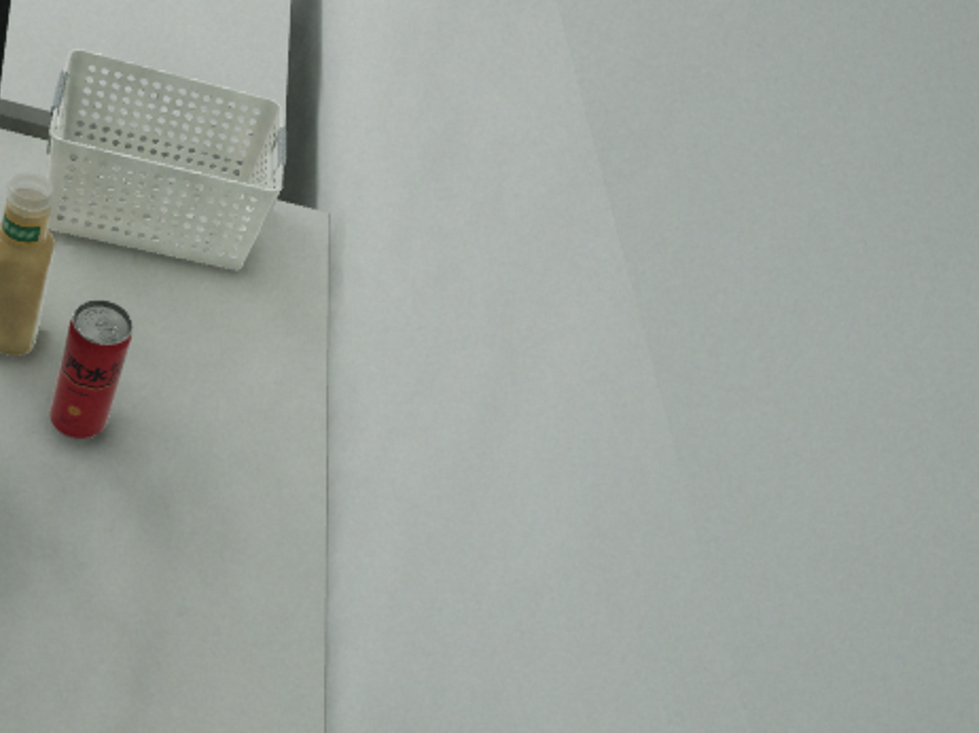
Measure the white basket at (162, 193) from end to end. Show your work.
Physical size: about 25.9 cm
Edge pixels: (49, 135), (281, 187)
Apparent size = sqrt((281 - 49)^2 + (187 - 135)^2) = 238 px
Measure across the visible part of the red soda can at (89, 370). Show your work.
Physical size: about 5.6 cm
Edge pixels: (61, 362), (120, 379)
Apparent size = sqrt((120 - 61)^2 + (379 - 362)^2) = 61 px
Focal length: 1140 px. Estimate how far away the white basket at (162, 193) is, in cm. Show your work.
Distance from the camera = focal length * physical size / apparent size = 1140 * 25.9 / 238 = 124.1 cm
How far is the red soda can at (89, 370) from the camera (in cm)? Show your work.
Distance from the camera = focal length * physical size / apparent size = 1140 * 5.6 / 61 = 104.7 cm
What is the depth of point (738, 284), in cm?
53.6
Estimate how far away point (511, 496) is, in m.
0.733
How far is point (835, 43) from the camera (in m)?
0.504
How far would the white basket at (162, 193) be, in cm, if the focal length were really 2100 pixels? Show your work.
Distance from the camera = focal length * physical size / apparent size = 2100 * 25.9 / 238 = 228.5 cm
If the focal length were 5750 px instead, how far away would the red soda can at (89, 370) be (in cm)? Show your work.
Distance from the camera = focal length * physical size / apparent size = 5750 * 5.6 / 61 = 527.9 cm
